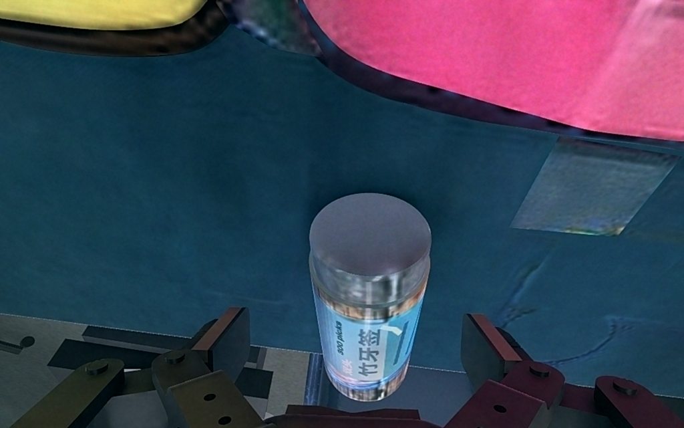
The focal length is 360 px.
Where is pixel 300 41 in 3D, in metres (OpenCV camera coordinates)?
(-0.014, -0.060, 0.125)

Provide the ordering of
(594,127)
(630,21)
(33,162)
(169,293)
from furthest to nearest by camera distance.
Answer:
(169,293), (33,162), (594,127), (630,21)

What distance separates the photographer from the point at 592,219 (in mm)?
173

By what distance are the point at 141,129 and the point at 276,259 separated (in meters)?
0.095

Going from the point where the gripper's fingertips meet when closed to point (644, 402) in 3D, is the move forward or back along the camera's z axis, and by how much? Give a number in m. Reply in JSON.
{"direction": "back", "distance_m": 0.066}

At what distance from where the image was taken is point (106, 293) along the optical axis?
0.798 ft

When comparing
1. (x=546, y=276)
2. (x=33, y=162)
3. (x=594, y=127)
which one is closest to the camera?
(x=594, y=127)

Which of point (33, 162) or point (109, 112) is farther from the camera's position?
point (33, 162)

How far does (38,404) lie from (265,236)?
121 mm

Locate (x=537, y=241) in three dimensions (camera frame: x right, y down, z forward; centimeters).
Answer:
(10.0, 1.4, 18.5)

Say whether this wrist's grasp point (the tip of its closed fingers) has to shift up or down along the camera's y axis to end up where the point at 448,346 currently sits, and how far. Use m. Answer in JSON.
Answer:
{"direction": "down", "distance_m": 0.048}

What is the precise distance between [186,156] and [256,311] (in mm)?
123

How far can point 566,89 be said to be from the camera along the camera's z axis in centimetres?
13.1

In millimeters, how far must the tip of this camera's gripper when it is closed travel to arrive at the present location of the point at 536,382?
74

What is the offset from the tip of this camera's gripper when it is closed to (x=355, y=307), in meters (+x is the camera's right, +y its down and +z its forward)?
(0.000, -0.010, -0.009)

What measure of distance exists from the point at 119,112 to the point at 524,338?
0.267m

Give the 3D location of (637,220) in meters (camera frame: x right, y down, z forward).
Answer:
(0.140, 0.003, 0.172)

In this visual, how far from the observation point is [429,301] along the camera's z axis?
8.88 inches

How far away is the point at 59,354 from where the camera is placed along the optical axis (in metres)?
0.285

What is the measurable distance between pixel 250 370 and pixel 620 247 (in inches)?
10.85

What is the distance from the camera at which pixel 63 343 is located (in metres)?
0.292

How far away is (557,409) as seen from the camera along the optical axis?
9.3cm

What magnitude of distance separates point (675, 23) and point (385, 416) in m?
0.146

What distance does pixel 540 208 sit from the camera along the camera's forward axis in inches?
6.74

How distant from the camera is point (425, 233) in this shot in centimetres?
14.7

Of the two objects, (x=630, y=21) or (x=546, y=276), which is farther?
(x=546, y=276)

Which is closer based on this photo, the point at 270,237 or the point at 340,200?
the point at 340,200
